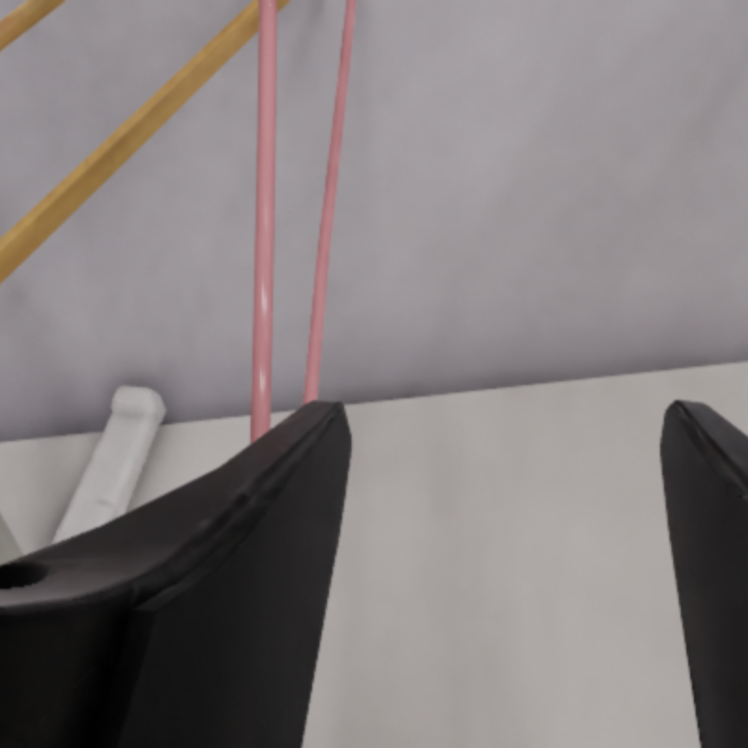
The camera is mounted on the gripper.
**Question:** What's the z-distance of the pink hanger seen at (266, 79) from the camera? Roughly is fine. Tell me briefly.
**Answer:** 23 cm or so.

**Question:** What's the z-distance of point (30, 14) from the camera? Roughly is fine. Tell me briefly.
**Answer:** 31 cm or so.

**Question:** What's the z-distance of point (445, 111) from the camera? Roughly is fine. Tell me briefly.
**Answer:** 56 cm or so.

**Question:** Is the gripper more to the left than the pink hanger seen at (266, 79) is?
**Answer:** no

